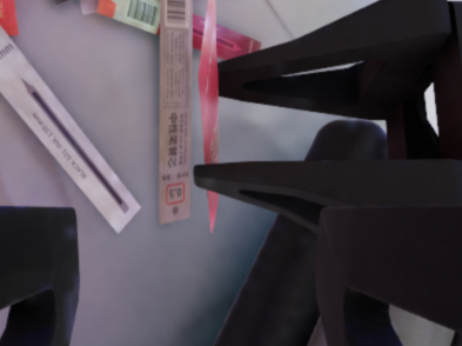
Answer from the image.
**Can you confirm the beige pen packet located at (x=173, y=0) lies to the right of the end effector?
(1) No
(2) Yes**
(1)

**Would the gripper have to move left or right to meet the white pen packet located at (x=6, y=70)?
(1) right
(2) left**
(2)

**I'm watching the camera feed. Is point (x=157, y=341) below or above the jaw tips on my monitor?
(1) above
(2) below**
(2)

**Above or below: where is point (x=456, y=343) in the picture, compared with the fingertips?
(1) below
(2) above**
(1)

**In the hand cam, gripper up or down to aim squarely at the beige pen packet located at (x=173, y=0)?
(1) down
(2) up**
(2)

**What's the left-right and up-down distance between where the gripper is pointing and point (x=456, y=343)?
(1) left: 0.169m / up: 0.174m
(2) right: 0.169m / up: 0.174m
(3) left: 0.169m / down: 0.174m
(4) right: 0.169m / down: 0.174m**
(4)

